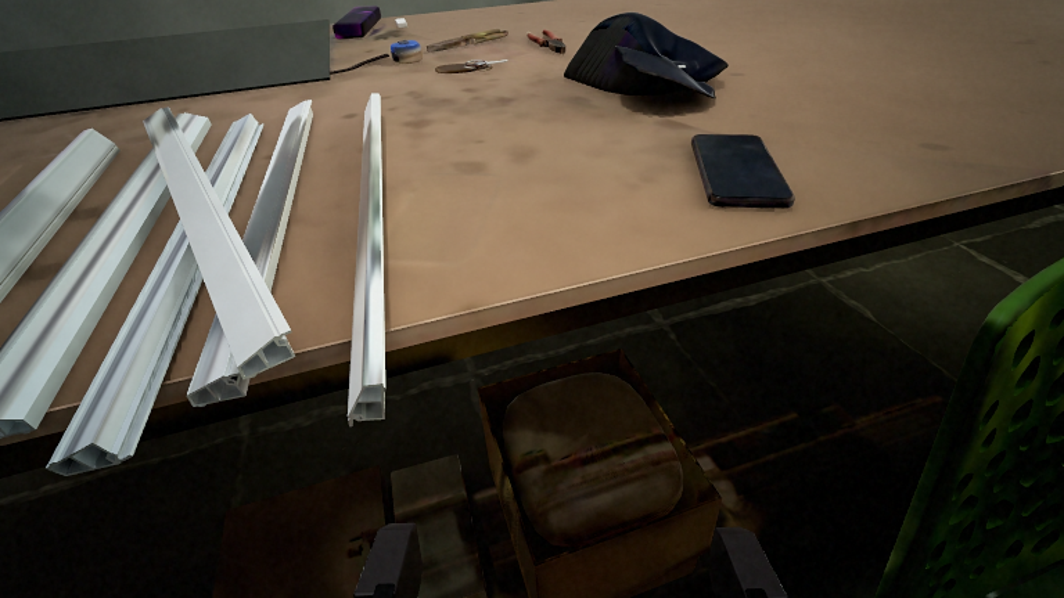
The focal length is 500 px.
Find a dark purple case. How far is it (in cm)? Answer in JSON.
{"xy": [369, 15], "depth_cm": 105.9}
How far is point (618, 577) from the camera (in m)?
0.709
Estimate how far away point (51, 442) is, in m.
0.315
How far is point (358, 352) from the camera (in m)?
0.282
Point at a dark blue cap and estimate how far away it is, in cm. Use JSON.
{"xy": [617, 46], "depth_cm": 64.8}
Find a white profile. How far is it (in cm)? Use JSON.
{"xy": [115, 433], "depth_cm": 25.5}
